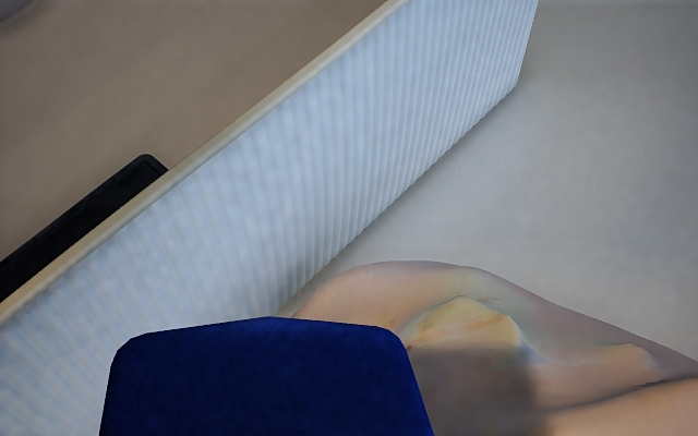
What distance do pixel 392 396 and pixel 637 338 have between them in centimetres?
21.4

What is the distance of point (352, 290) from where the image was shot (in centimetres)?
35.5

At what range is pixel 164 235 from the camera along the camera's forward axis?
0.929 feet

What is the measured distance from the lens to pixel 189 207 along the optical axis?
284 millimetres

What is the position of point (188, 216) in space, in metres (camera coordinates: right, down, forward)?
(-0.056, -0.001, 0.288)

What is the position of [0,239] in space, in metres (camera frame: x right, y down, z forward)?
(-0.184, 0.011, 0.439)

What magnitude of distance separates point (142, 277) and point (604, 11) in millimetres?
362

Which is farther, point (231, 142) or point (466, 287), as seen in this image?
point (466, 287)

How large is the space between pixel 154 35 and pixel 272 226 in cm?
23.1

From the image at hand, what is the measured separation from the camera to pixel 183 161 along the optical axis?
0.268 metres

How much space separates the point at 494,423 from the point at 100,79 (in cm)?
33.8

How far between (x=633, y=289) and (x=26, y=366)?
0.287 metres

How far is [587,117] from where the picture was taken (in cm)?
47.6

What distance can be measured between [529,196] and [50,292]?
27.2cm

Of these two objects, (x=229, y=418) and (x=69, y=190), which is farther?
(x=69, y=190)

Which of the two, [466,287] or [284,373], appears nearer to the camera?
[284,373]

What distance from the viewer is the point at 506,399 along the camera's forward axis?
281 millimetres

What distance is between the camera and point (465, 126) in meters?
0.460

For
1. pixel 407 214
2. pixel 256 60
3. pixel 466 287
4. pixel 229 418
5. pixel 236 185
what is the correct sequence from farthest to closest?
1. pixel 256 60
2. pixel 407 214
3. pixel 466 287
4. pixel 236 185
5. pixel 229 418

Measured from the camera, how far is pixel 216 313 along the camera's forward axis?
351mm

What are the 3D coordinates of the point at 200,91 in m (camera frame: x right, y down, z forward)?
(-0.088, -0.075, 0.491)

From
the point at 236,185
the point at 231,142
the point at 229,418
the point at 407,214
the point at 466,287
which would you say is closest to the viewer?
the point at 229,418

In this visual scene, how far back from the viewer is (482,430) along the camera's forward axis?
0.881 ft
